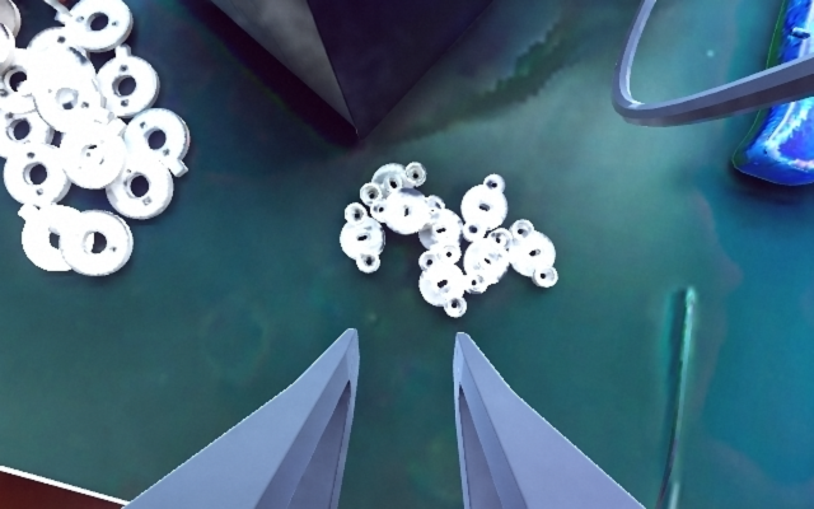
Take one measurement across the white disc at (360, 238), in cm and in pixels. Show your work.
Real size ≈ 1.8 cm
Opposite edges: (346, 253), (378, 222)
Size in pixels = √((378 - 346)² + (253 - 222)²) = 45 px
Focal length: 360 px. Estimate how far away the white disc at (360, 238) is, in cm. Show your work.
Distance = focal length × real size / size in pixels = 360 × 1.8 / 45 = 14.4 cm
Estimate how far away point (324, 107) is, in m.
0.154
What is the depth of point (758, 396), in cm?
14.0
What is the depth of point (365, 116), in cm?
13.5
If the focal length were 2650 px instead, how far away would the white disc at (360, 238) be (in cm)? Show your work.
Distance = focal length × real size / size in pixels = 2650 × 1.8 / 45 = 106.0 cm
